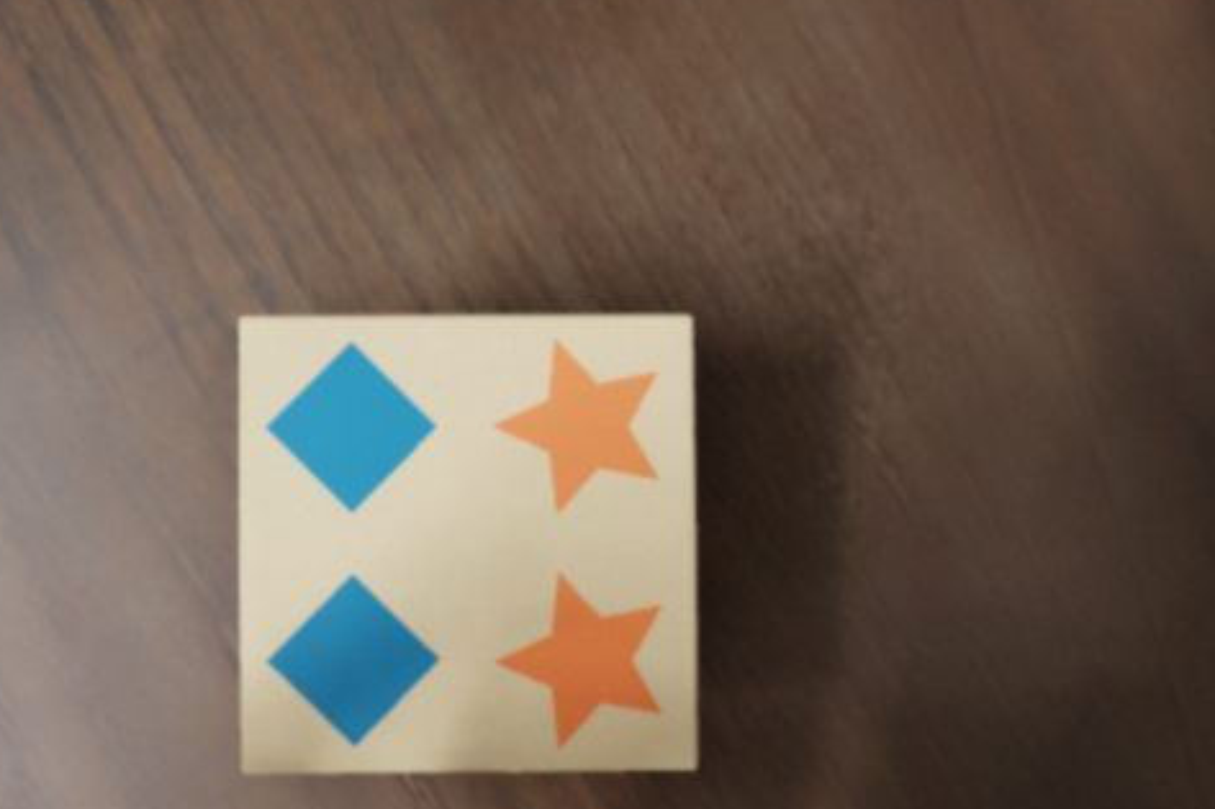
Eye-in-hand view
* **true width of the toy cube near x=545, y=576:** 5 centimetres
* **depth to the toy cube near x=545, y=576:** 11 centimetres
